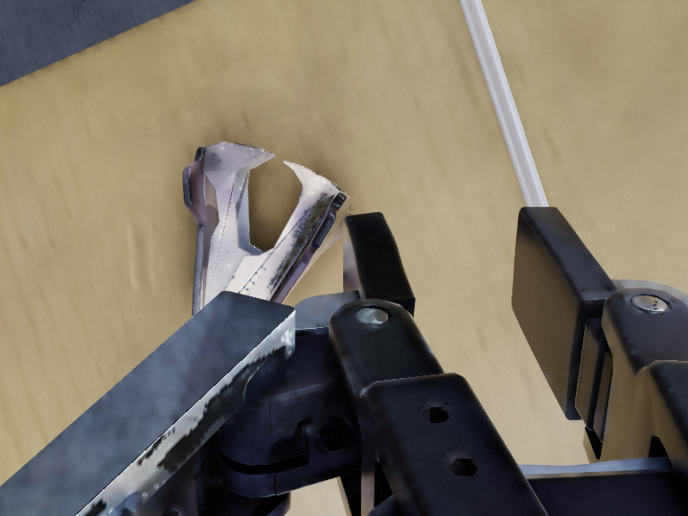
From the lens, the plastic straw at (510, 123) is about 26.2 cm away.
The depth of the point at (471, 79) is 27.0 cm.
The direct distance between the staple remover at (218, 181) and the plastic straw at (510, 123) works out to 8.5 cm.
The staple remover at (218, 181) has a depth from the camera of 24.9 cm.
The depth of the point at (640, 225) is 26.2 cm.
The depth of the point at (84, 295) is 27.5 cm.
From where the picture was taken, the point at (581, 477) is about 9.8 cm away.
